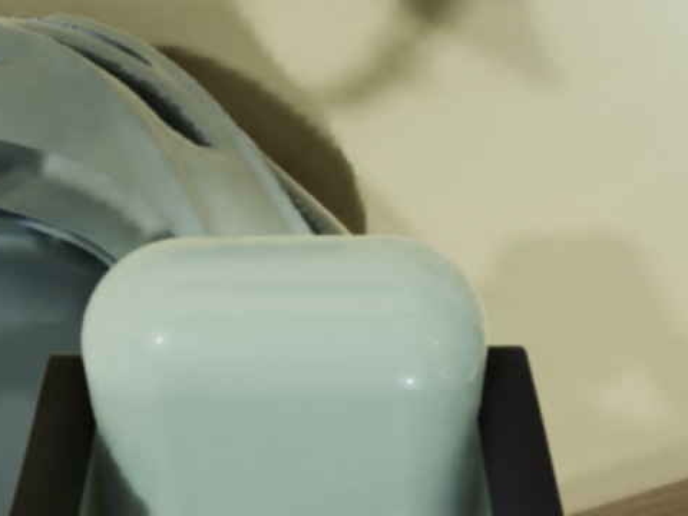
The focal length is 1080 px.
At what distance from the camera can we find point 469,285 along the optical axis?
4.47 inches

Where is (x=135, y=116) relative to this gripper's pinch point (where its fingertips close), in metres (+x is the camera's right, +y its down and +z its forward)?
(-0.034, -0.045, 0.075)

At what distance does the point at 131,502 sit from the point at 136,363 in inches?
0.87

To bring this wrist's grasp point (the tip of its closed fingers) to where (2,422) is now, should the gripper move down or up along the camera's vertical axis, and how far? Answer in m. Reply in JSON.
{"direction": "down", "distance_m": 0.037}

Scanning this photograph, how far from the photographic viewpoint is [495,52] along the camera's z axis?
29.5 centimetres

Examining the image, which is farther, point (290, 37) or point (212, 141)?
point (290, 37)

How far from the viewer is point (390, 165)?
32.2 centimetres

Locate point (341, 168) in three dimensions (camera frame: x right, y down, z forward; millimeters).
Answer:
(-1, -27, 324)

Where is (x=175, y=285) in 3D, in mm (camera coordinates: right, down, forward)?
(-17, 3, 108)

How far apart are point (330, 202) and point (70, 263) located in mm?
80

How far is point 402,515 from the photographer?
0.395 feet

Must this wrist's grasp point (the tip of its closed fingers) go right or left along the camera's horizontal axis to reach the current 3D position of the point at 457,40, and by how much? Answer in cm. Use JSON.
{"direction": "right", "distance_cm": 3.8}

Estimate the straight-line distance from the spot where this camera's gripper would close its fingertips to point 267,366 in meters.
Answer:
0.03

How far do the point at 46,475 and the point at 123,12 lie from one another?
0.21 m

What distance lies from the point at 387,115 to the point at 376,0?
3.6 cm

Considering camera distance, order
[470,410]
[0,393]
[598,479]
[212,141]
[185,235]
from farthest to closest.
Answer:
[598,479] > [0,393] > [212,141] > [185,235] > [470,410]

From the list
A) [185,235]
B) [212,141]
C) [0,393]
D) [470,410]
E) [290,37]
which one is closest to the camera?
[470,410]

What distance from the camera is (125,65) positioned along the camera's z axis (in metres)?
0.23

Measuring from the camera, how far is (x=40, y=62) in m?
0.21

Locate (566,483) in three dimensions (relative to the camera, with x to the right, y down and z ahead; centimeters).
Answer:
(8.3, 8.4, 40.5)

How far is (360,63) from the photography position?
11.84 inches

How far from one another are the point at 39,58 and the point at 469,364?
134 millimetres

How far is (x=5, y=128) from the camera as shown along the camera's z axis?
0.630 ft

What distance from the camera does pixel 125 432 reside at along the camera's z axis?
112 millimetres

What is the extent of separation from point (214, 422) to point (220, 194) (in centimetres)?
11.7

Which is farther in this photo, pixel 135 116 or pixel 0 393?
pixel 0 393
